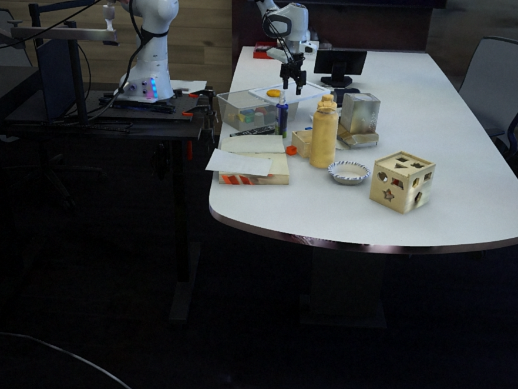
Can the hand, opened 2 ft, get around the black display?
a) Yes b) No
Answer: a) Yes
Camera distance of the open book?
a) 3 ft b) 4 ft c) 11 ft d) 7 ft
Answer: d) 7 ft
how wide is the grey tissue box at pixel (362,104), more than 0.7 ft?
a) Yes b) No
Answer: b) No
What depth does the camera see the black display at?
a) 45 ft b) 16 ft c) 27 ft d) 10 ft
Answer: d) 10 ft
